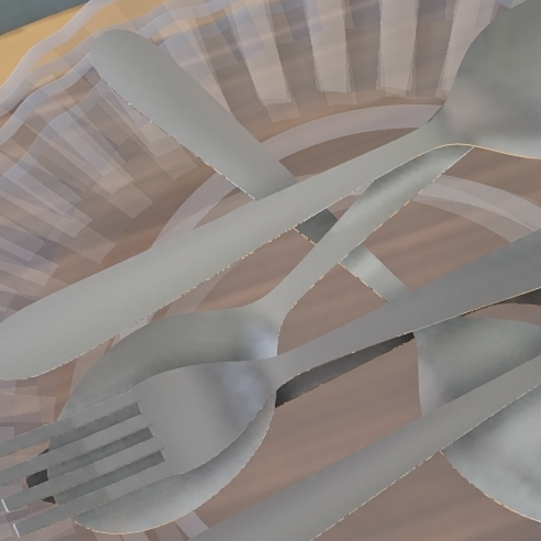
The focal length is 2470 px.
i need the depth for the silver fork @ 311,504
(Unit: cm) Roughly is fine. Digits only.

50

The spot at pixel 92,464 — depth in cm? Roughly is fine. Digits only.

51

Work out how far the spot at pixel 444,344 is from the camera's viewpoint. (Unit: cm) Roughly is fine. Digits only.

53

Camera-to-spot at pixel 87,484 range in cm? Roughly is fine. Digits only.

51

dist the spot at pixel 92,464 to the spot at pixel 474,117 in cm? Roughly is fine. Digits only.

11

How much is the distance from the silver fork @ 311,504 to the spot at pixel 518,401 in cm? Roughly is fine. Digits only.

5

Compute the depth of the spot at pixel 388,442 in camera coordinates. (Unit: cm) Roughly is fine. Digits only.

51

